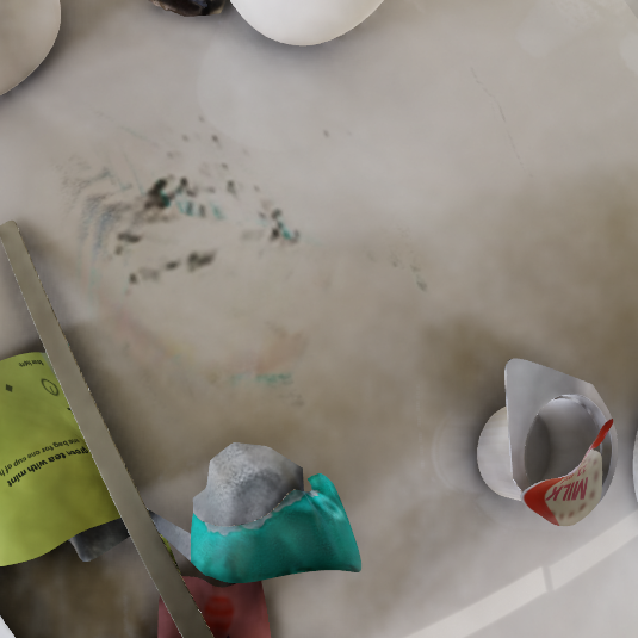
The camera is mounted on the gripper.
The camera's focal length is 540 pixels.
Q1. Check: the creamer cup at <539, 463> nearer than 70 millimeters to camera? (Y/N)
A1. N

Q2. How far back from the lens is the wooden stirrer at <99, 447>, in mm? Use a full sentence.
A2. The wooden stirrer at <99, 447> has a depth from the camera of 113 millimeters.

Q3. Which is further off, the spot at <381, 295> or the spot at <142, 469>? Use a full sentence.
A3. Checking the spot at <381, 295> against the spot at <142, 469>, the farther from the camera turns out to be the spot at <381, 295>.

